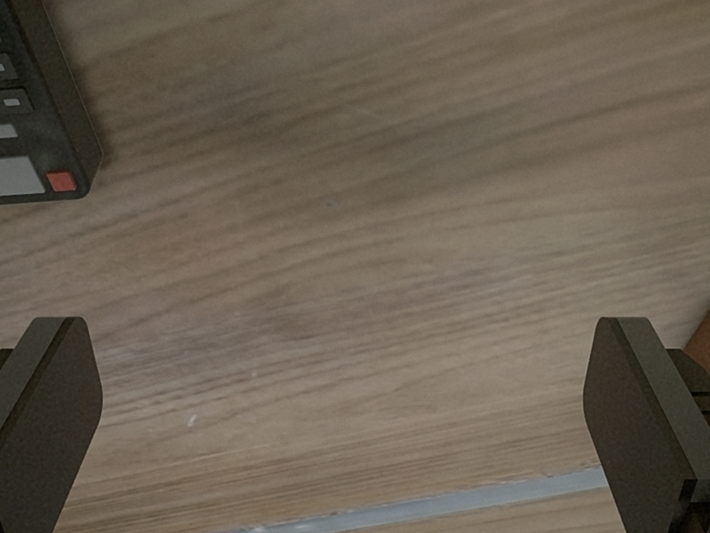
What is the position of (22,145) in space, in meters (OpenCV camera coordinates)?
(-0.085, -0.031, 0.191)

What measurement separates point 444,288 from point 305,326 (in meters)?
0.053

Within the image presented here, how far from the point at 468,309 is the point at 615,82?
95mm

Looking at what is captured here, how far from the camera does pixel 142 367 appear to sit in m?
0.285

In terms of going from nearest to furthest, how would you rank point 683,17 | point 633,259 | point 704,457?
point 704,457 < point 683,17 < point 633,259

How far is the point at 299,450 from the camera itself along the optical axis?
0.327 m

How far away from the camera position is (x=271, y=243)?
0.787 feet

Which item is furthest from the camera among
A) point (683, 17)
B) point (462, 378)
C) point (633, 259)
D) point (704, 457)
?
point (462, 378)

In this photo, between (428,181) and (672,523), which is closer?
(672,523)

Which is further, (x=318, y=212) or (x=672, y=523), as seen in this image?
(x=318, y=212)

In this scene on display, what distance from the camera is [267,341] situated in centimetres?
27.4

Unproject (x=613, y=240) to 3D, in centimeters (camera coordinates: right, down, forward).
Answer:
(8.3, -0.8, 23.8)

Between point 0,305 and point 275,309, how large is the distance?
9.6cm

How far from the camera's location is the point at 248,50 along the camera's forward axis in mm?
192

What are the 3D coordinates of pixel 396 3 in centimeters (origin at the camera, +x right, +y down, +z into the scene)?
(1.0, -6.5, 18.3)

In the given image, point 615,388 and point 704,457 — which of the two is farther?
point 615,388

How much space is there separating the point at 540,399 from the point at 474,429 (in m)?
0.032

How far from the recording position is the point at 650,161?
0.710 feet

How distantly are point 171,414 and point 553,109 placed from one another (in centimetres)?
19.6

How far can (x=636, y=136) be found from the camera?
0.210m

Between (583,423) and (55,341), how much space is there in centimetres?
24.8

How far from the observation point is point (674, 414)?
10.0 cm

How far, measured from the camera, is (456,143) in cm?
21.2
